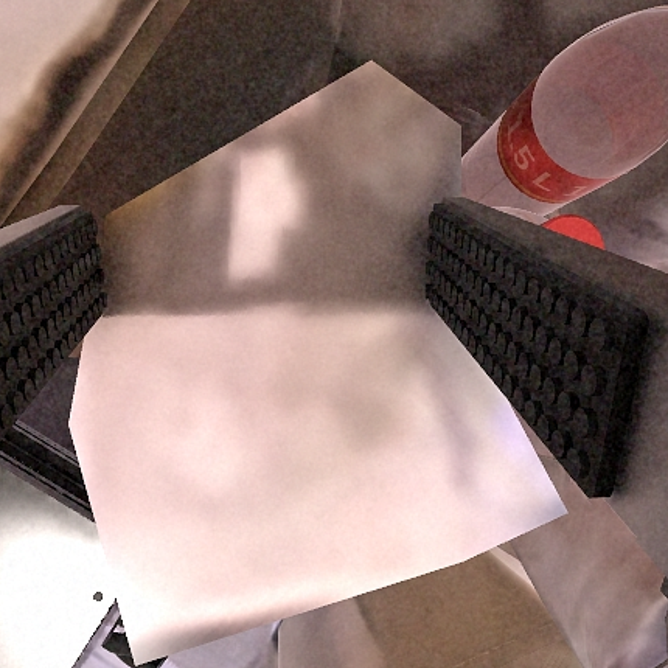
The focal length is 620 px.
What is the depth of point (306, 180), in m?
0.126
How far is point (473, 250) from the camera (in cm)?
9.6
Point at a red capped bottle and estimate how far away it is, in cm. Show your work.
Pixel: (577, 123)
Opposite edges: (546, 65), (626, 172)
Size in the image = sqrt((626 - 546)**2 + (172 - 65)**2) = 134 px
Physical size ~ 8.3 cm
Distance = focal length * physical size / size in the image = 620 * 8.3 / 134 = 38.4 cm
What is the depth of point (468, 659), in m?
0.522
